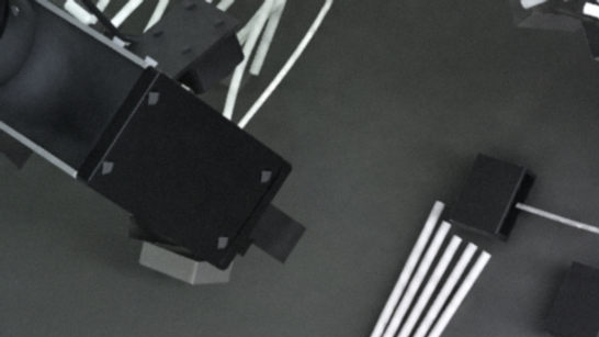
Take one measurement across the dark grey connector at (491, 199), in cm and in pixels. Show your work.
Physical span ≈ 3.1 cm
Opposite edges: (476, 232), (509, 161)
Span in the image = sqrt((509 - 476)^2 + (232 - 161)^2) = 78 px
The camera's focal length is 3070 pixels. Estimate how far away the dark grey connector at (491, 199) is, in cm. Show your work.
Depth = focal length * physical span / span in the image = 3070 * 3.1 / 78 = 122.0 cm
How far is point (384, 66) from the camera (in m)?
1.270
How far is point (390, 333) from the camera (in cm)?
121.6
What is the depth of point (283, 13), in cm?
130.8
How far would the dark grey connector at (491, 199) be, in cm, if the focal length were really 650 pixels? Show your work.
Depth = focal length * physical span / span in the image = 650 * 3.1 / 78 = 25.8 cm
